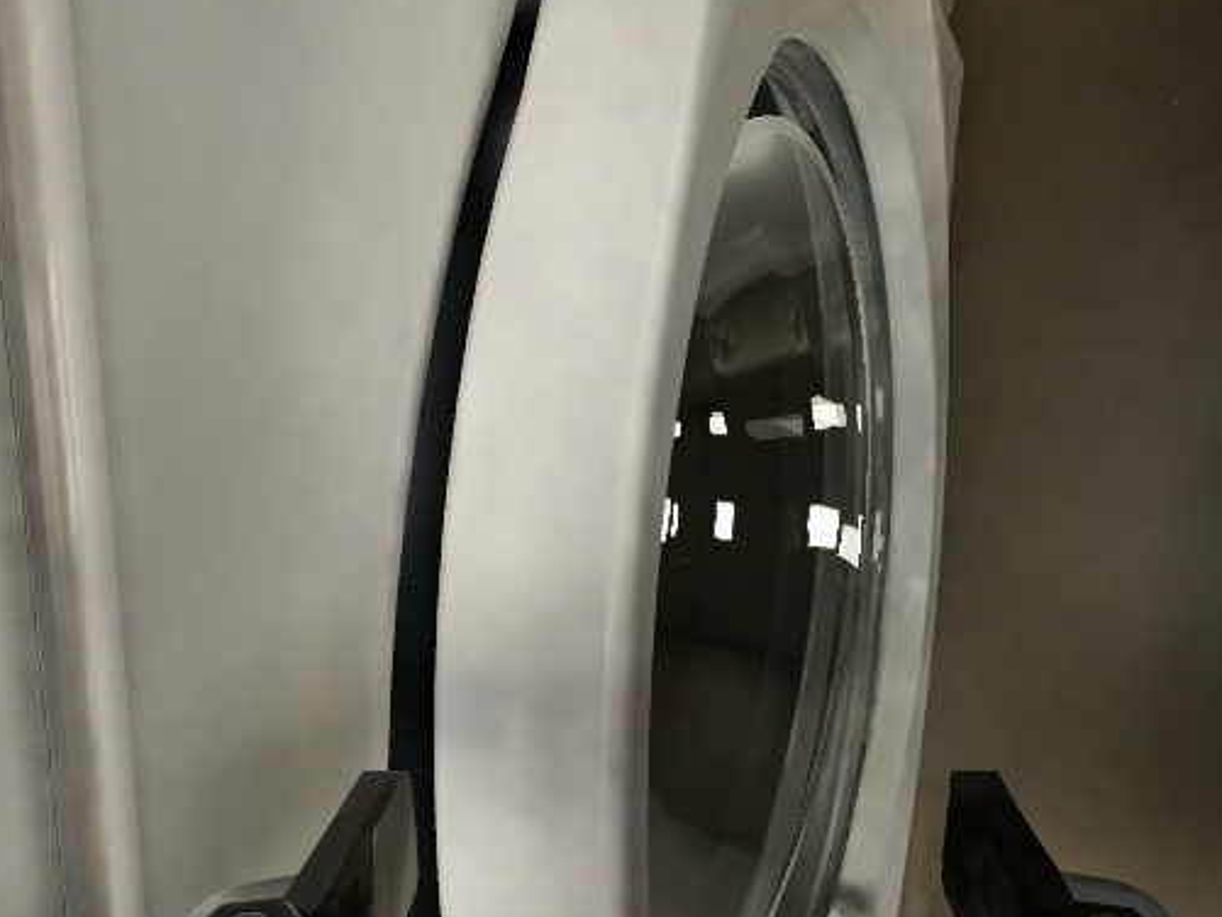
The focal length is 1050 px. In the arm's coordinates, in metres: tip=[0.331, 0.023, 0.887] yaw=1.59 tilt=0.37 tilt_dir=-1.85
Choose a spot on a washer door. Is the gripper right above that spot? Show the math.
Washer door: at (737, 396)
Going straight down, the gripper lands at: (1012, 443)
Gap right in the image ≈ -0.111 m
Gap up in the image ≈ 0.052 m
Image right, in the arm's axes = (cos(yaw), sin(yaw)) = (cos(1.59), sin(1.59)) = (-0.019, 1.000)
Image up, in the arm's axes = (-sin(yaw), cos(yaw)) = (-1.000, -0.019)
Move = gap right * image right + gap up * image up = -0.111 * (-0.019, 1.000) + 0.052 * (-1.000, -0.019) = (-0.050, -0.112) m
New position = tip + move = (0.331, 0.023) + (-0.050, -0.112) = (0.281, -0.089) m
Distance to move = sqrt((-0.050)^2 + (-0.112)^2) = 0.123 m
Lined up (within 0.02 m)? 0.123 >= 0.02, so no
